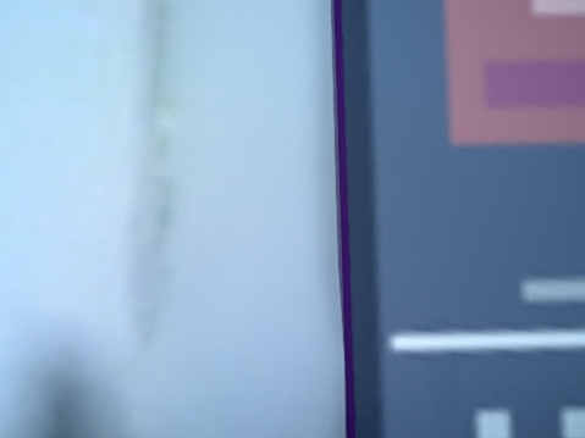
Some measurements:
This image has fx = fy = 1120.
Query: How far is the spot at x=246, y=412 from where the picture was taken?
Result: 185 mm.
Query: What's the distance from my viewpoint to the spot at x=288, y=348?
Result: 186 mm.
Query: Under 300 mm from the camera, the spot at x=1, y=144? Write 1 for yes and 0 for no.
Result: 1
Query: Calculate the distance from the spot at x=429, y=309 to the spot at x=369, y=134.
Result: 30 mm.
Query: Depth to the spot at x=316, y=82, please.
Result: 192 mm.
